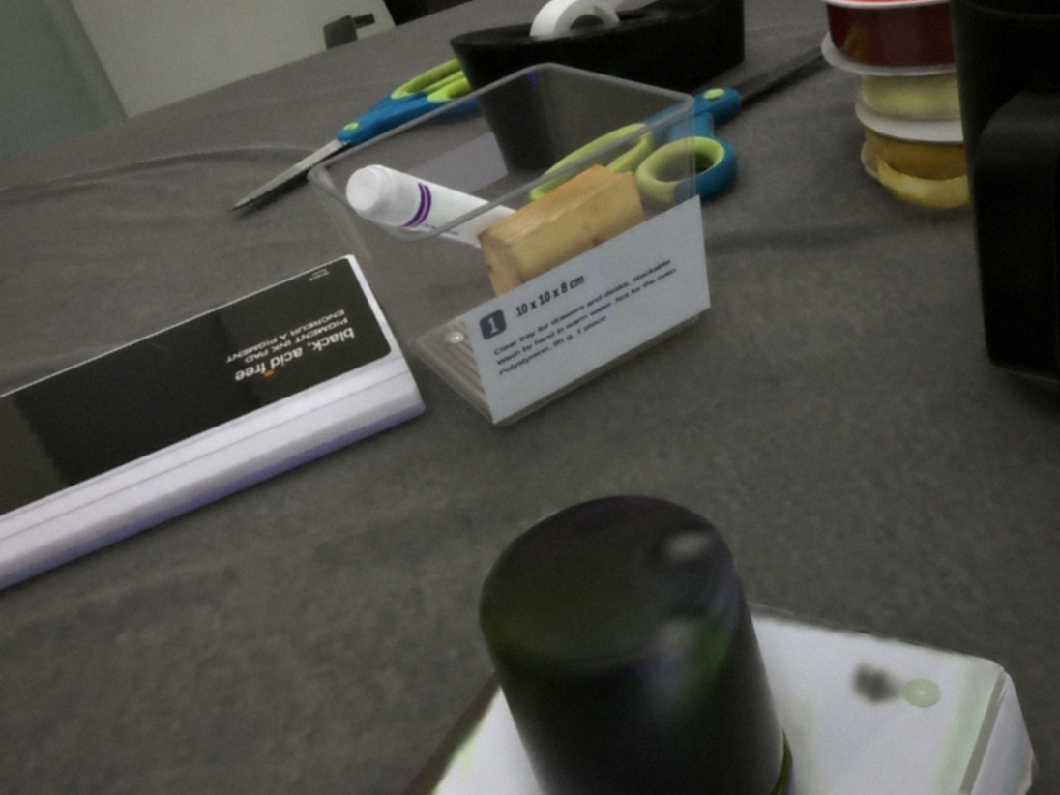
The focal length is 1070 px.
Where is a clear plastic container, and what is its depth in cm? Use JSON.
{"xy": [611, 204], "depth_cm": 31.6}
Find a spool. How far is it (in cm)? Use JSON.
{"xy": [892, 156], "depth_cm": 39.2}
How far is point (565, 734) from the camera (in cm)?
13.5
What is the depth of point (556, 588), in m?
0.140
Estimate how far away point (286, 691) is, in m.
0.277
